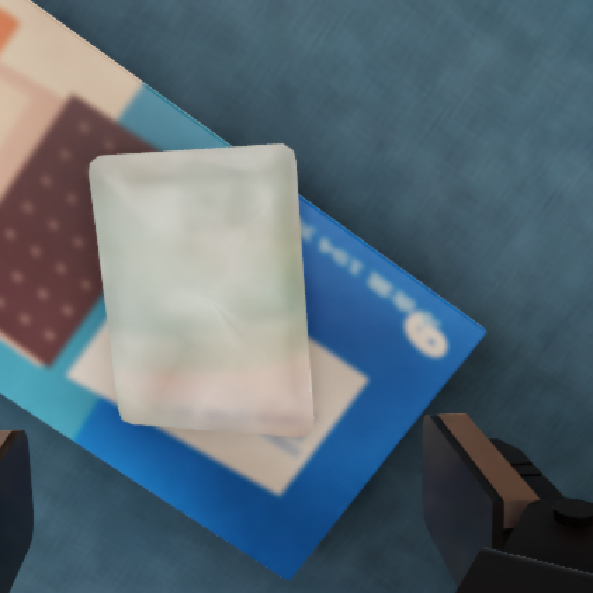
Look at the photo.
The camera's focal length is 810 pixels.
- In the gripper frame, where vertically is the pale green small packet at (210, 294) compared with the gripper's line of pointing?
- up 0.7 in
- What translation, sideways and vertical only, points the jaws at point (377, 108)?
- right 2.0 in; up 2.7 in
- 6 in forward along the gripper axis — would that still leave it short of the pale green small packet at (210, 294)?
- no
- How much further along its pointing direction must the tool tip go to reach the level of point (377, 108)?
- roughly 5.2 in
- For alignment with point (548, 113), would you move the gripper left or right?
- right
